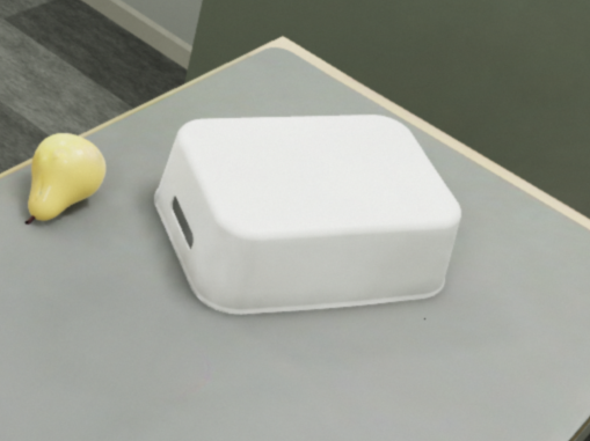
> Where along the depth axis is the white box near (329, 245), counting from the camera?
1.26 meters.
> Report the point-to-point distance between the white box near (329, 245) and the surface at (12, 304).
0.30 meters.
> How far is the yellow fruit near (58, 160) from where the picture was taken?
1.28 meters.
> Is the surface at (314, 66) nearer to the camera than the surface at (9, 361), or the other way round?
The surface at (9, 361).
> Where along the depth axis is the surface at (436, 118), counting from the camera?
2.01 meters.
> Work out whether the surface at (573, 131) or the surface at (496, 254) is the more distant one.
The surface at (573, 131).
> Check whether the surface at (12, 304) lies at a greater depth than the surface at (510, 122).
No.
